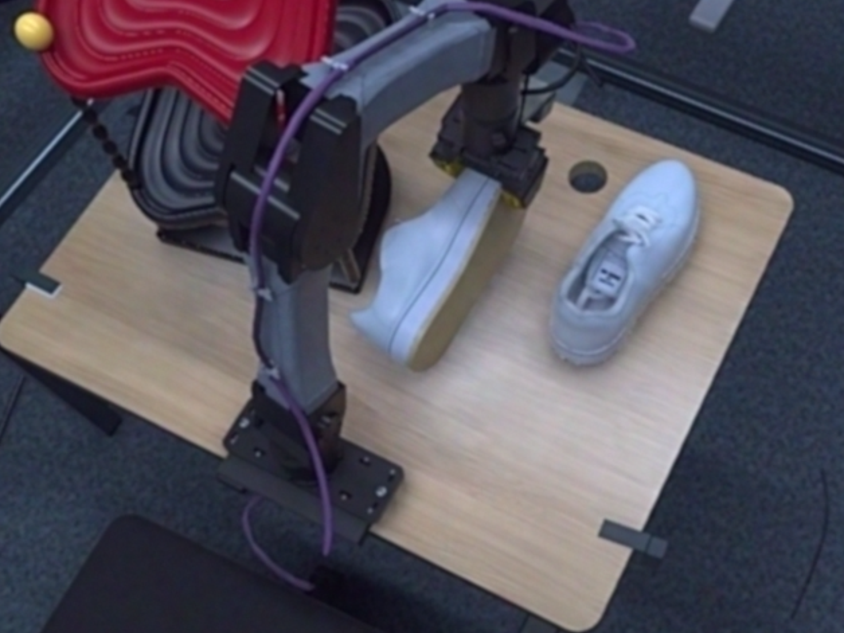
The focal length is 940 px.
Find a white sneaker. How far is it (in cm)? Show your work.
Pixel: (440, 245)
Endpoints: (385, 232), (480, 292)
Span in the image = sqrt((480 - 385)^2 + (292 - 232)^2) = 112 px
True span: about 12.6 cm
Depth = focal length * true span / span in the image = 940 * 12.6 / 112 = 105.8 cm
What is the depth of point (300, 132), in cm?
70.6
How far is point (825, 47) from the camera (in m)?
1.97
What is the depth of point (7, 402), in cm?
175.5
